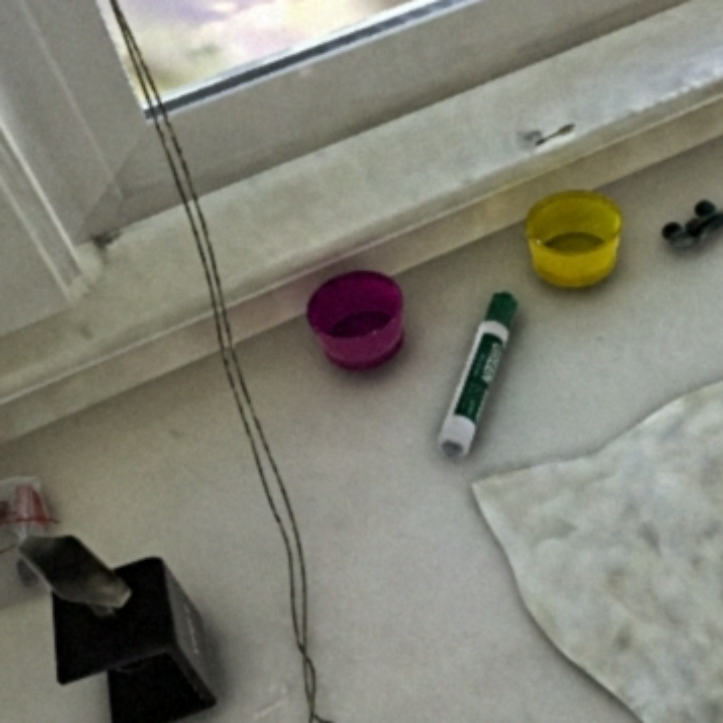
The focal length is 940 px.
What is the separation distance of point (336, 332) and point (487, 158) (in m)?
0.143

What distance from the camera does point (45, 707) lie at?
471 millimetres

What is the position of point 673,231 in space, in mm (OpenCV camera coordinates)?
(198, -82, 594)

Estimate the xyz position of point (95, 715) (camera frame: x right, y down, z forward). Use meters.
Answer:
(-0.131, 0.176, 0.463)

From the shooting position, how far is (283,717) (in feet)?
1.455

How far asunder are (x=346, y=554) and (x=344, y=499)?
35 millimetres

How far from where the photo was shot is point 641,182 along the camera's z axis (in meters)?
0.654

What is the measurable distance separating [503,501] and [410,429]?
0.252ft

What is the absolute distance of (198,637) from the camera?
1.500 ft

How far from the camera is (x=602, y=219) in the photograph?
603 mm

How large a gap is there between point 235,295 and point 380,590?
0.191 metres

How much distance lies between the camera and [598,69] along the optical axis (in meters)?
0.621

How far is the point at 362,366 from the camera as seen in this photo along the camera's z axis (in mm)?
574

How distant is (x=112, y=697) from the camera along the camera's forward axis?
460 millimetres
